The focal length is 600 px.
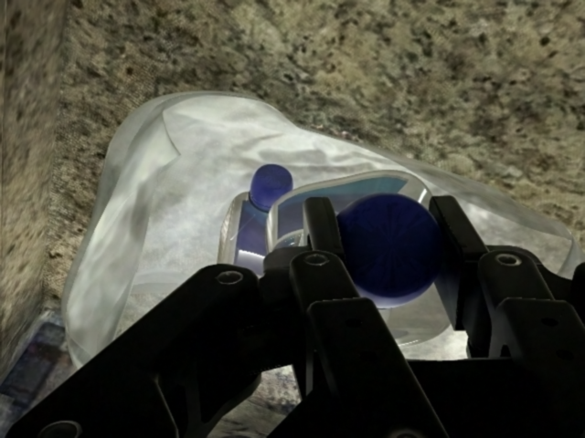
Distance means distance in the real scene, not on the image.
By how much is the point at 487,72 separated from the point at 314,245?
294mm

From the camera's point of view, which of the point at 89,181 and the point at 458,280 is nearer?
the point at 458,280

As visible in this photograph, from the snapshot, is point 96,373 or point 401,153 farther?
point 401,153

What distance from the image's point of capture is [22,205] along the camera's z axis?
1.717ft

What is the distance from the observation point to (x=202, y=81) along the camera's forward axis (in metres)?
0.451

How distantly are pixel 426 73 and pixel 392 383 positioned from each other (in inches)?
13.65

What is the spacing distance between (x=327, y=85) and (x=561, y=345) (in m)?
0.351

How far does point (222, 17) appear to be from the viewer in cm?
41.2

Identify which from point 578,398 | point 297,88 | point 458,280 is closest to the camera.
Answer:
point 578,398

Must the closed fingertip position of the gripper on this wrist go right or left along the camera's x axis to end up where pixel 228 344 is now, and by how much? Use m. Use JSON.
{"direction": "left", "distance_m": 0.038}

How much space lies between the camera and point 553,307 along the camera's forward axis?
10.5cm

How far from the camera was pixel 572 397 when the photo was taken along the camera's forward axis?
8.4 centimetres

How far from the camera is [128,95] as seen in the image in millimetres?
477

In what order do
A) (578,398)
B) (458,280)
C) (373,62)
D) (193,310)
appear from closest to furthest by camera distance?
(578,398), (193,310), (458,280), (373,62)

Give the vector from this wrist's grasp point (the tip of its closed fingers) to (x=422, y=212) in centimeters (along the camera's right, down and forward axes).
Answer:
(0.9, -0.4, -2.0)

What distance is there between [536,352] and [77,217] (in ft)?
1.839

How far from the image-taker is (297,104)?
0.443 meters

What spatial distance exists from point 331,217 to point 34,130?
1.287 feet

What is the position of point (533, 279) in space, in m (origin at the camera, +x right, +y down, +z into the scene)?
(0.049, 0.012, 0.122)

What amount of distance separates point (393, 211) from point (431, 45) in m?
0.266

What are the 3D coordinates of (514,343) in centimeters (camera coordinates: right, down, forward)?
(3.7, 2.1, 10.0)

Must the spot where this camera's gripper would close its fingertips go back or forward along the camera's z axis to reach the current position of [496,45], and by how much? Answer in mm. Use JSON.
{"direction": "forward", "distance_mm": 202}

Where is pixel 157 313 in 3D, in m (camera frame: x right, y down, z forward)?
(-0.025, 0.017, 0.111)

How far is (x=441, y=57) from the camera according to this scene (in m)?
0.391

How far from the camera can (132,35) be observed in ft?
1.439

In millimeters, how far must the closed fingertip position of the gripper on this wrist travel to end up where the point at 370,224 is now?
22

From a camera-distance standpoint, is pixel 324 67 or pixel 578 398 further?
pixel 324 67
